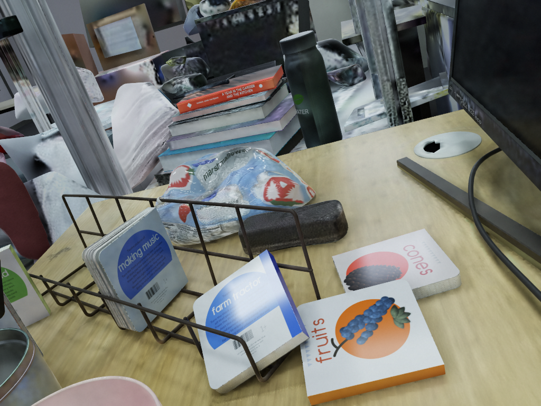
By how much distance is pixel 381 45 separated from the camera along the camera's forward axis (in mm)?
843

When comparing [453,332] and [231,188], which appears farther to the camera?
[231,188]

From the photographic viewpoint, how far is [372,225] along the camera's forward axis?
558 mm

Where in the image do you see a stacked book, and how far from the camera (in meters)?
[253, 128], 0.977 meters

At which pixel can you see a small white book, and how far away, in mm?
[364,341], 371 mm

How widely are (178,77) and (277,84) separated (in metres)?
0.542

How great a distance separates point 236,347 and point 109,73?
5.875 feet

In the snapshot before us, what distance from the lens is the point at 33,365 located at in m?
0.369

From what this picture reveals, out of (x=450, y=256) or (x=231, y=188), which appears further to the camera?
(x=231, y=188)

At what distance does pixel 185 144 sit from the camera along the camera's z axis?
1052 millimetres

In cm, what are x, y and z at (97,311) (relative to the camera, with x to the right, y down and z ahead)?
(-20.2, 12.6, 56.2)

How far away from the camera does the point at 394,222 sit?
1.806 feet

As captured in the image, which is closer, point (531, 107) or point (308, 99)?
point (531, 107)

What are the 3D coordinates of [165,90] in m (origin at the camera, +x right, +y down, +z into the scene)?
(-0.315, -0.339, 1.447)

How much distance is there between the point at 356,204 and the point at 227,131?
1.499ft

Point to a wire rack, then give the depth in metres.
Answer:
[258, 375], 0.378 metres

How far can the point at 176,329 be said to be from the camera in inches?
19.01

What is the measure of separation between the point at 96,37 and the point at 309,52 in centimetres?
150.2

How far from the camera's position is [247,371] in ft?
1.251

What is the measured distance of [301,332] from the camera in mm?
372
